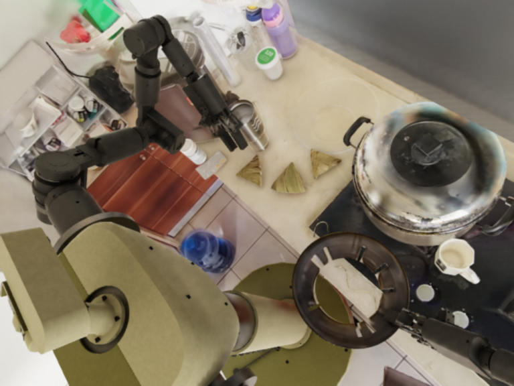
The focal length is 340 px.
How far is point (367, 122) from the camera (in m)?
0.86
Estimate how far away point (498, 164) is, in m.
0.68
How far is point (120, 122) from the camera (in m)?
1.45
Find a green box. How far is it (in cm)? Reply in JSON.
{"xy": [106, 16], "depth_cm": 117.4}
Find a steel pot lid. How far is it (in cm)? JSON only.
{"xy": [406, 147], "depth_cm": 72.6}
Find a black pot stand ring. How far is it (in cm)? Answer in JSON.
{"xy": [329, 329], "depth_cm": 76.4}
